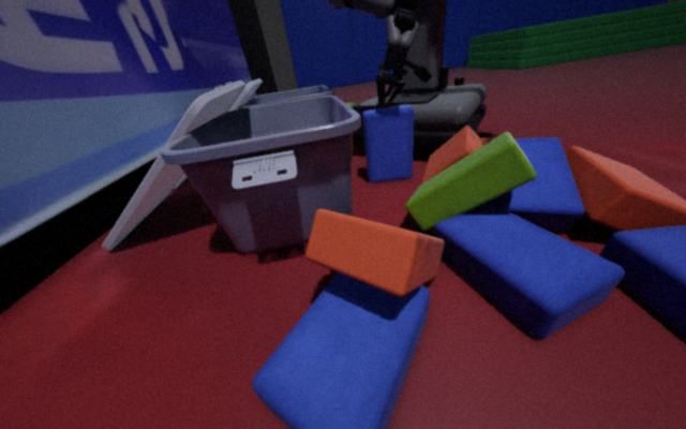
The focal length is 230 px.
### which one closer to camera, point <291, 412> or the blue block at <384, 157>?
point <291, 412>

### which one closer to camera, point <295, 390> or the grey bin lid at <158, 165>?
point <295, 390>

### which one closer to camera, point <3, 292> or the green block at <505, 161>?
the green block at <505, 161>

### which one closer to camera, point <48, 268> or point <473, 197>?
point <473, 197>

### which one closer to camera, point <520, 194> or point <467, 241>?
point <467, 241>

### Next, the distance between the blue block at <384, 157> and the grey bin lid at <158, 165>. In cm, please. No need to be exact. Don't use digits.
sixty centimetres

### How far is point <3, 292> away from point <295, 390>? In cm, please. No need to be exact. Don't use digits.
seventy-six centimetres

